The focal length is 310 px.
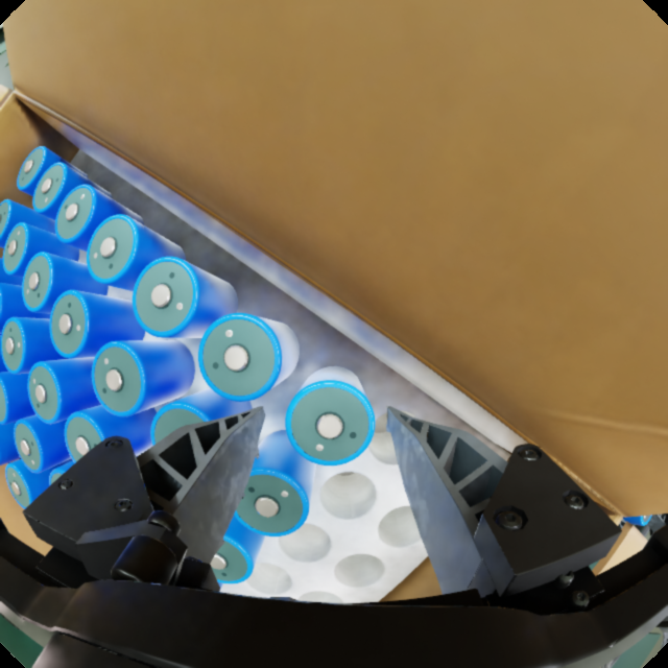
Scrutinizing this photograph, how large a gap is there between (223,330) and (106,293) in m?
0.139

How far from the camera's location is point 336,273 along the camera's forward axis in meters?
0.077

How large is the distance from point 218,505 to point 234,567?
0.344 feet

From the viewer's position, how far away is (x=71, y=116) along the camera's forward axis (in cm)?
8.5

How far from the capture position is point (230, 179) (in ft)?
0.232

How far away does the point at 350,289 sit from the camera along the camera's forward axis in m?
0.079

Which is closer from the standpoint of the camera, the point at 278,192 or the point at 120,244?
the point at 278,192

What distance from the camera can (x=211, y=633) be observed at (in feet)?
0.040

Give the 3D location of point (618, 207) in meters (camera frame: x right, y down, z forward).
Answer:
(0.042, -0.019, 0.030)

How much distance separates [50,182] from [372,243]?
232mm

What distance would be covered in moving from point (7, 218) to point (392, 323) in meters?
0.289

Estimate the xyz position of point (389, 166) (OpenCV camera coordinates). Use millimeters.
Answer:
(10, -29, 48)

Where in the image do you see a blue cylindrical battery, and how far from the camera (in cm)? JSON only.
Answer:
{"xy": [324, 411], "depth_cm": 13.2}

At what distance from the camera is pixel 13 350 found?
5.20 inches

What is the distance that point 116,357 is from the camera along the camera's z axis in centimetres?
13.3

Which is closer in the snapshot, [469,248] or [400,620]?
[400,620]

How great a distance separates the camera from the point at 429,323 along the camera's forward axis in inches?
2.84

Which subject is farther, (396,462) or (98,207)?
(396,462)
